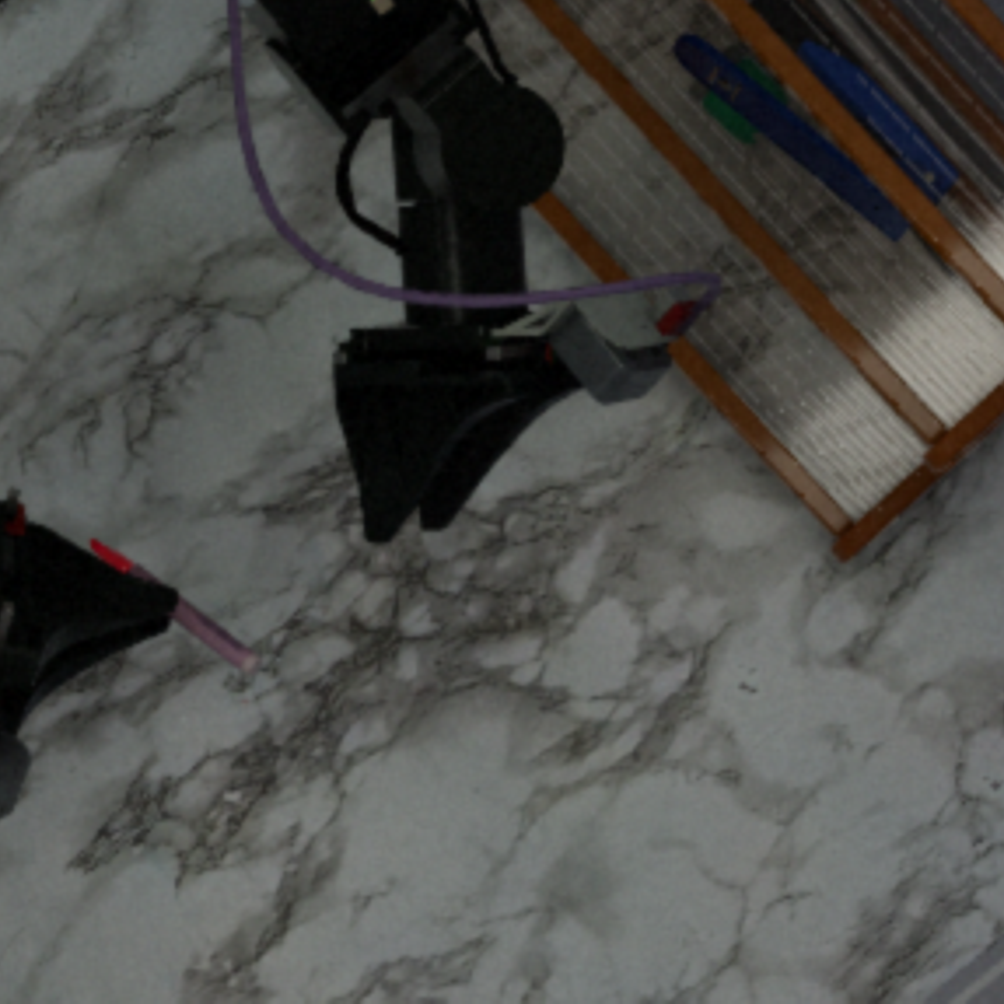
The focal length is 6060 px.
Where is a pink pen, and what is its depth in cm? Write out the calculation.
Position in the image: (218, 634)
Edges: (175, 605), (258, 670)
Apparent size = √((258 − 175)² + (670 − 605)²) = 105 px
True size ≈ 5.1 cm
Distance = focal length × true size / apparent size = 6060 × 5.1 / 105 = 294.3 cm
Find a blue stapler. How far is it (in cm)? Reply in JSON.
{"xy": [711, 68], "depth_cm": 295.0}
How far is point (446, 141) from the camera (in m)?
2.667
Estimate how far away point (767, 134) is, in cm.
296.9
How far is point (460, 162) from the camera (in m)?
2.669
